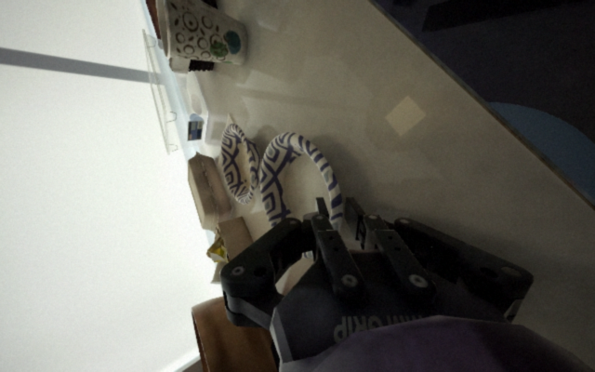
What depth does the camera see the patterned paper bowl located at [246, 159] at?
375 mm
What depth does the camera see the takeaway container located at [217, 201] at?
485 mm
What depth does the camera see the clear plastic bin located at [182, 96] at?
512 mm
